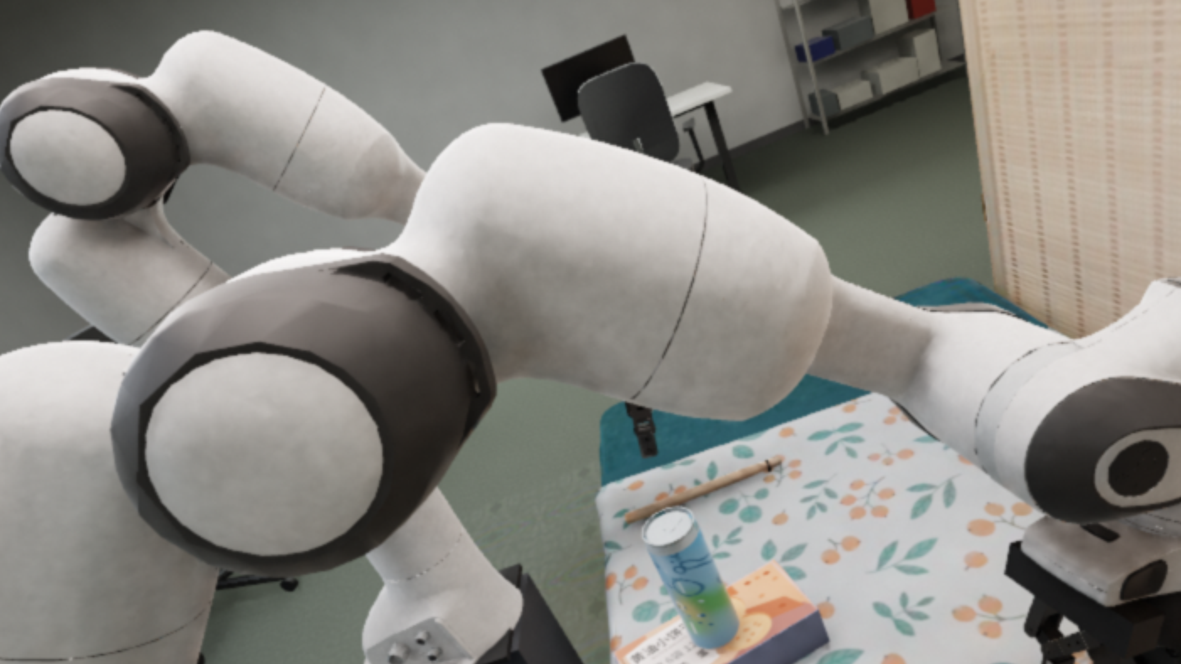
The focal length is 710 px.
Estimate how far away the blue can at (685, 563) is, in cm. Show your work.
Actual span ≈ 15.0 cm
Edges: (660, 510), (724, 645)
Span in pixels = √((724 − 660)² + (645 − 510)²) = 149 px
Depth = focal length × actual span ÷ span in pixels = 710 × 15.0 ÷ 149 = 71.5 cm
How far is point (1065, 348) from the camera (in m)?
0.40
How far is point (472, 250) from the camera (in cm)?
26.9
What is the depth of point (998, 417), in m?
0.40
